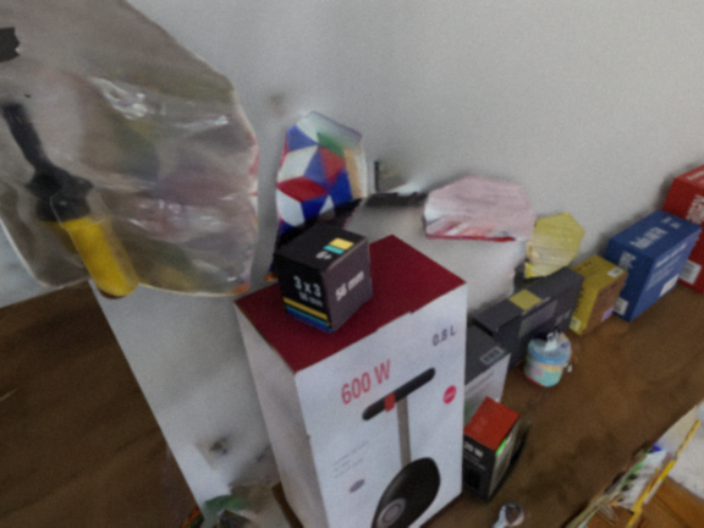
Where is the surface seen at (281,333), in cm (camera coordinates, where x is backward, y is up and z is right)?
(-41.2, -5.9, -6.0)

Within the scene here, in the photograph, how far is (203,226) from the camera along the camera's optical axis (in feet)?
1.248

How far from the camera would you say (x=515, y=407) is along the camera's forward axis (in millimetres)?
749

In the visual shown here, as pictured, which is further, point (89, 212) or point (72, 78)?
point (89, 212)

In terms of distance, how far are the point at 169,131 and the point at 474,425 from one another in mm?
484

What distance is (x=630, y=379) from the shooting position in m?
0.786

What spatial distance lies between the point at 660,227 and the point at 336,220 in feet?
2.343

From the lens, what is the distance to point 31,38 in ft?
0.929

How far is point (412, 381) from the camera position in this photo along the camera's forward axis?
470mm

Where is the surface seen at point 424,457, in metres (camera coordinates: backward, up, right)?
(-0.544, -0.221, 0.083)

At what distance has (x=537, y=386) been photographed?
0.780m

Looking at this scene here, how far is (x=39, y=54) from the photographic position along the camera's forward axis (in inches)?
11.31

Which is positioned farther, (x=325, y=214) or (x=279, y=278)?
(x=325, y=214)

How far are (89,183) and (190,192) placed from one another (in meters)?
0.065

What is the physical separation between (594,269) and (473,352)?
34.4 centimetres

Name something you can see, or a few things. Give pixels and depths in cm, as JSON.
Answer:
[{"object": "white appliance box", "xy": [381, 458], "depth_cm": 49.3}, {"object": "clear bag", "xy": [25, 81], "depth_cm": 29.5}, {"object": "small multicoloured container", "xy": [546, 358], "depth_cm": 74.0}, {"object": "pink packet", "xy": [446, 218], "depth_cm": 57.8}, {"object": "blue radio box", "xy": [653, 238], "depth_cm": 85.5}, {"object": "black puzzle cube box", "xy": [317, 268], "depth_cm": 37.6}]

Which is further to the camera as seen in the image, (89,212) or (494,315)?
(494,315)

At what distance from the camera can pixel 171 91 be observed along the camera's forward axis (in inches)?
12.93
